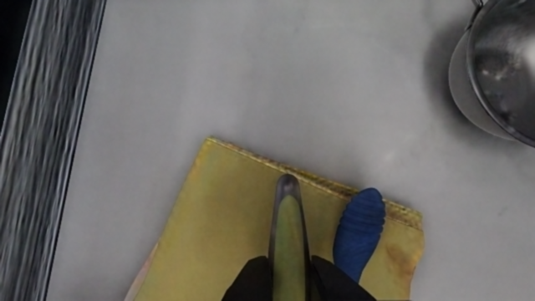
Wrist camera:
The blue-handled spoon at 362,207 lies to the gripper's right.
The vertical component of the blue-handled spoon at 362,207's offset from the gripper axis, in the wrist image, is 0.033 m up.
The along-axis distance from the fingertips to the blue-handled spoon at 362,207 works out to 0.005 m.
